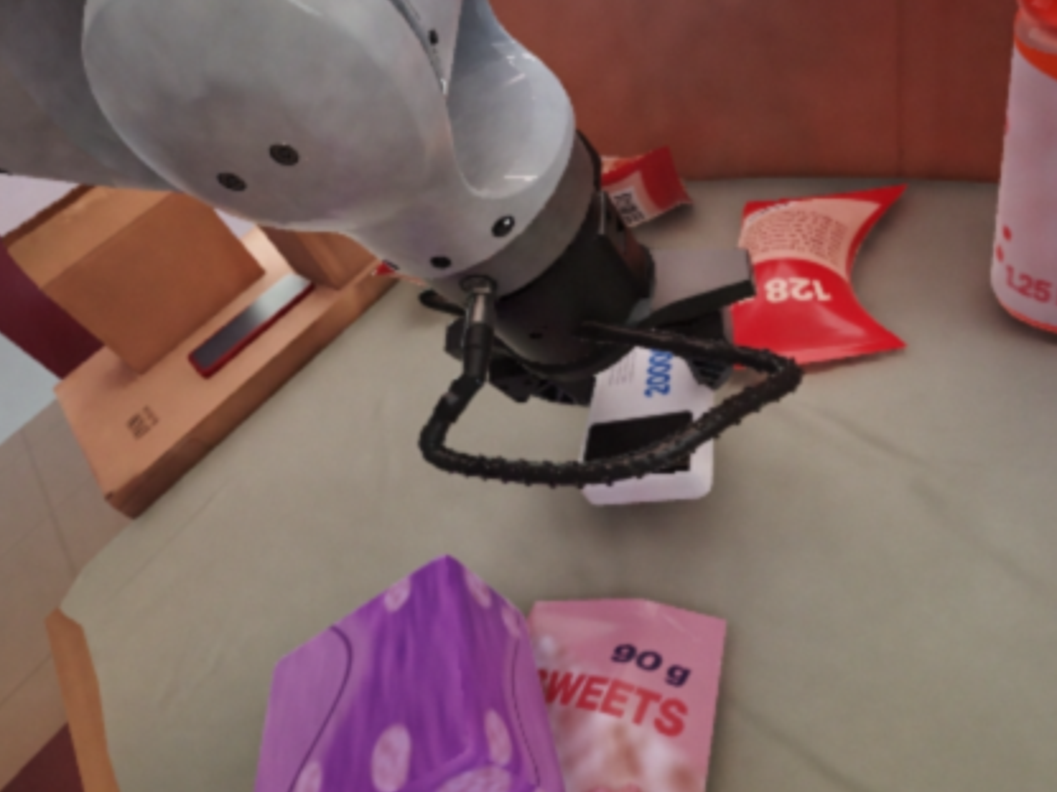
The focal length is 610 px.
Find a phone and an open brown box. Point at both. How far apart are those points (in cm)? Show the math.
Phone: at (255, 327), depth ≈ 69.2 cm
Open brown box: at (98, 235), depth ≈ 70.0 cm
Offset in the image plane ≈ 21.2 cm
Depth offset = 70.0 − 69.2 = 0.8 cm
Straight-line distance = √(offset in the image plane² + depth offset²) = √(21.2² + 0.8²) = 21.2 cm
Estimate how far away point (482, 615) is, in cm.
27.9
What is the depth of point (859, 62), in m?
0.424
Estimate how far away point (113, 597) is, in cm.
52.9
